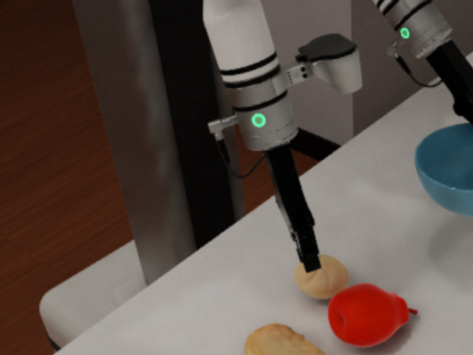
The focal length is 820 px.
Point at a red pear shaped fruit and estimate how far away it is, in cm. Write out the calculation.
Location: (361, 319)
Edge pixels: (337, 337), (390, 292)
Size in the image = √((390 − 337)² + (337 − 292)²) = 70 px
True size ≈ 8.1 cm
Depth = focal length × true size / size in the image = 820 × 8.1 / 70 = 94.9 cm
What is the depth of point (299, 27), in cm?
225.6
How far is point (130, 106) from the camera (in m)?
1.278
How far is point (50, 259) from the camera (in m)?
2.249
